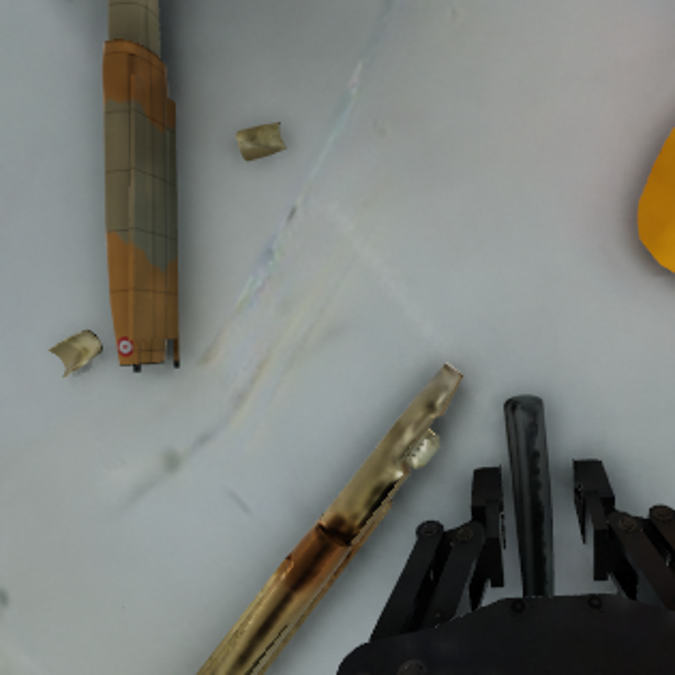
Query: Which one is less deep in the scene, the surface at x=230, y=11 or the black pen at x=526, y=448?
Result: black pen at x=526, y=448
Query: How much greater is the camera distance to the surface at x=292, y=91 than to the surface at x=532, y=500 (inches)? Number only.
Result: 1.3
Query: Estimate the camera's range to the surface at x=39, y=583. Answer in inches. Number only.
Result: 8.7
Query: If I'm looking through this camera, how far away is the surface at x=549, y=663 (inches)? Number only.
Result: 3.9
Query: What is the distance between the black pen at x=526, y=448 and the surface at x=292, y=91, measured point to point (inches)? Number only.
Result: 5.8
